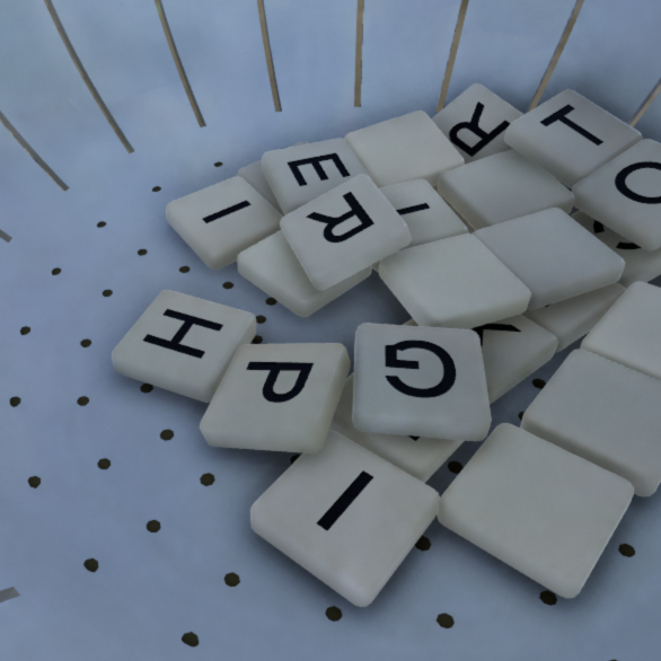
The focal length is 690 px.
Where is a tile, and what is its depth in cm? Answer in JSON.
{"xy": [326, 509], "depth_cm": 9.2}
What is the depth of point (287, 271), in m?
0.128
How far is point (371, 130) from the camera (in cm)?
14.9
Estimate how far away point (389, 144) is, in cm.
14.6
